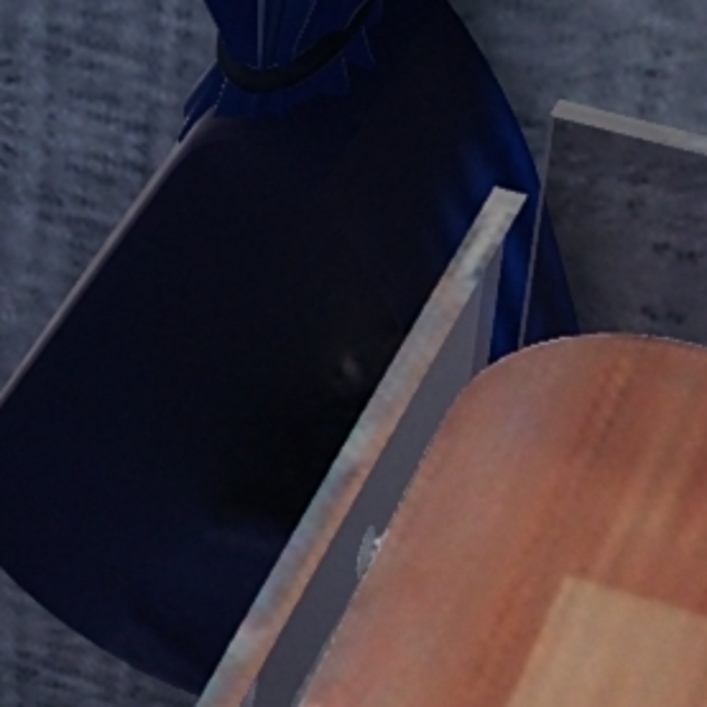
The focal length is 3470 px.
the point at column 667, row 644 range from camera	13.4 inches
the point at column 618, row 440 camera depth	14.3 inches
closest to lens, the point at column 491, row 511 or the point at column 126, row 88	the point at column 491, row 511
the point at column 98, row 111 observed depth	16.6 inches
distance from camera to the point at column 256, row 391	15.2 inches
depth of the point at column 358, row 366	14.9 inches
